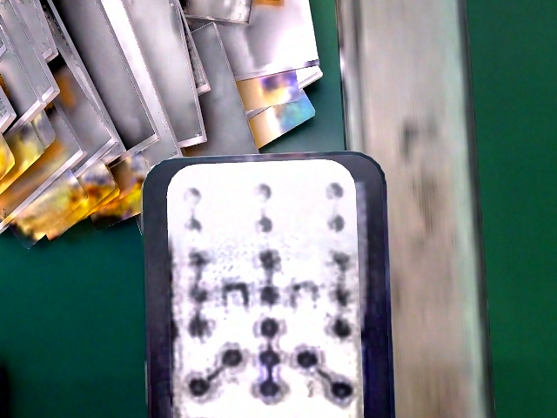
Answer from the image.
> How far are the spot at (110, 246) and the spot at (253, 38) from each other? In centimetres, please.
9cm
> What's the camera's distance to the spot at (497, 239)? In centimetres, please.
15cm
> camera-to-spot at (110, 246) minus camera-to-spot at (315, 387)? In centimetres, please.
7cm
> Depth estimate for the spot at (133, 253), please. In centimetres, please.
14cm
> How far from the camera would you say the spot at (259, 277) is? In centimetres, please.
8cm
